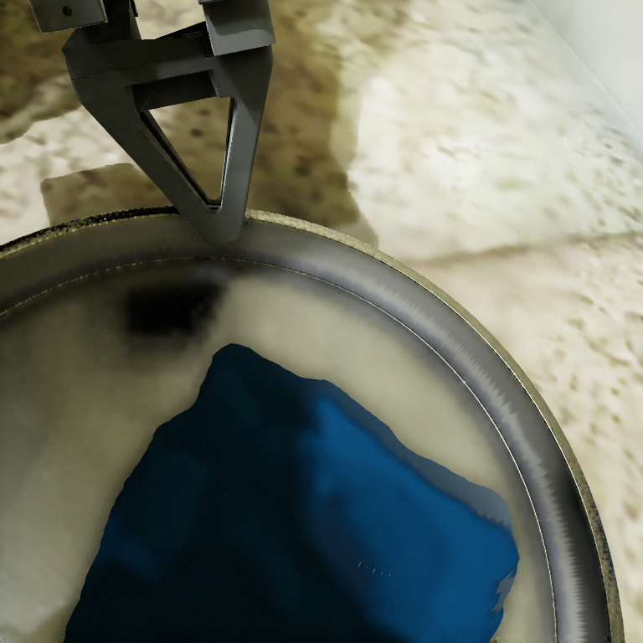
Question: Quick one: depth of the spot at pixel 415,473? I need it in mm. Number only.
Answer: 217

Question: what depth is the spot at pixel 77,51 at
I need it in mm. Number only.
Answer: 180

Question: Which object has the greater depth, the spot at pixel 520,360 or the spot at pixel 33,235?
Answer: spot at pixel 520,360

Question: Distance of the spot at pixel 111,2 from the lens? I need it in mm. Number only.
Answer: 226

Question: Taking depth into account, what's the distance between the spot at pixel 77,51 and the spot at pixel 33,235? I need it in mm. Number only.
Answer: 71

